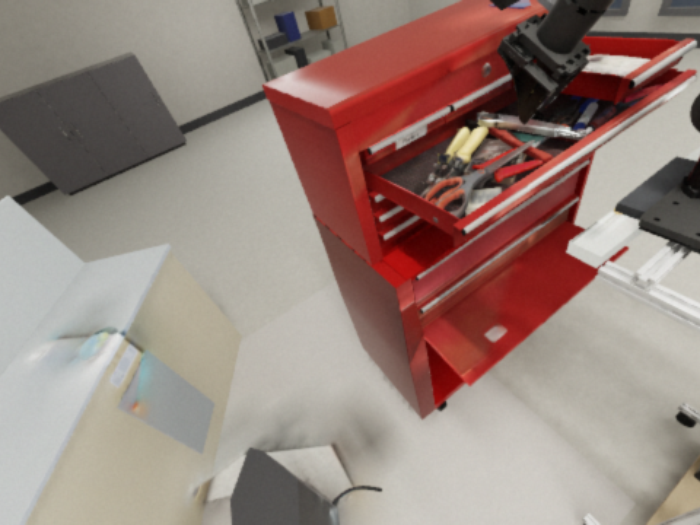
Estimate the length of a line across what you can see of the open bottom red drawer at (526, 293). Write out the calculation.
Real size ≈ 16.5 cm
Edges: (504, 267), (548, 319)
Size in pixels = √((548 − 504)² + (319 − 267)²) = 68 px
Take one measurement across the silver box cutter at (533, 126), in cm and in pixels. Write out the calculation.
Real size ≈ 17.0 cm
Edges: (477, 118), (586, 134)
Size in pixels = √((586 − 477)² + (134 − 118)²) = 110 px
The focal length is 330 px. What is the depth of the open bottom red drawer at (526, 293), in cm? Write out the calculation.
Depth = focal length × real size / size in pixels = 330 × 16.5 / 68 = 80.1 cm
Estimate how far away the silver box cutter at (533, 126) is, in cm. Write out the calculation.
Depth = focal length × real size / size in pixels = 330 × 17.0 / 110 = 51.0 cm
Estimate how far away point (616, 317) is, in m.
1.25
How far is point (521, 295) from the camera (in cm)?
77.8
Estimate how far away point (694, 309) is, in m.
0.35
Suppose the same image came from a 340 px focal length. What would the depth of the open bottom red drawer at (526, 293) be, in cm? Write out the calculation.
Depth = focal length × real size / size in pixels = 340 × 16.5 / 68 = 82.5 cm
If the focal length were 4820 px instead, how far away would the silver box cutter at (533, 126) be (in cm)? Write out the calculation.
Depth = focal length × real size / size in pixels = 4820 × 17.0 / 110 = 744.9 cm
